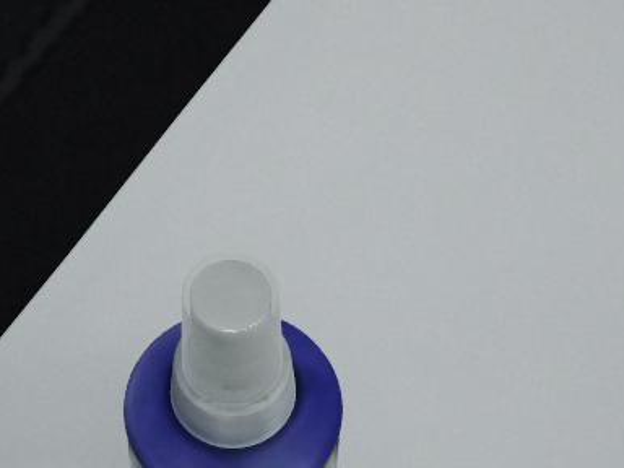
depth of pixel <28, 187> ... 1.641 metres
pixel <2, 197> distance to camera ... 1.637 metres
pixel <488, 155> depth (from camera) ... 0.845 metres
